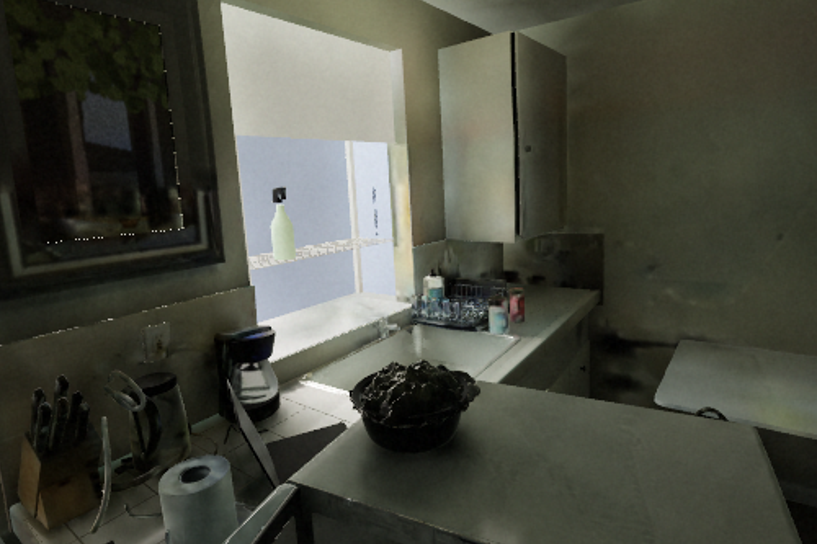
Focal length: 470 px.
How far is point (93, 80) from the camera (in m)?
1.118
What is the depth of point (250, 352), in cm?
131.5
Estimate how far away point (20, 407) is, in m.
1.031
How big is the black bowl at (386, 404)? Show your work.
Real size ≈ 17.3 cm
Edges: (367, 431), (468, 375)
Apparent size = √((468 − 367)² + (431 − 375)²) = 115 px
